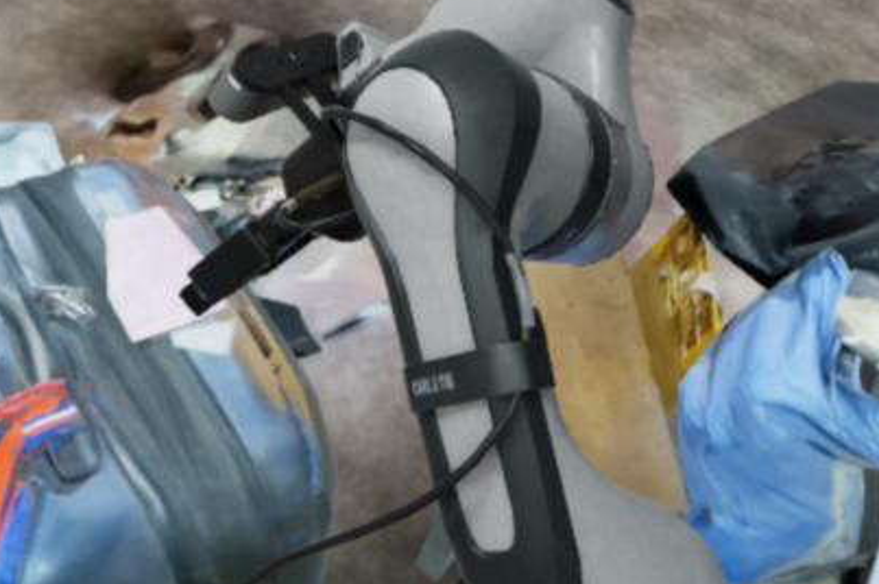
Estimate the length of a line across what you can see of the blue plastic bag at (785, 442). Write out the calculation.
Real size ≈ 35.5 cm
Opposite edges: (733, 316), (836, 562)
Size in the image = sqrt((836 - 733)^2 + (562 - 316)^2) = 267 px
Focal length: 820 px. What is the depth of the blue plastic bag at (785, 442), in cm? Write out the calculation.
Distance = focal length * real size / size in the image = 820 * 35.5 / 267 = 109.0 cm
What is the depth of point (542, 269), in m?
1.261
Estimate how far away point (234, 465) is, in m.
0.594
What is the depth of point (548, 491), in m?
0.324
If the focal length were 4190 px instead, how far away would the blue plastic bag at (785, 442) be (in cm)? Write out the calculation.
Distance = focal length * real size / size in the image = 4190 * 35.5 / 267 = 557.1 cm
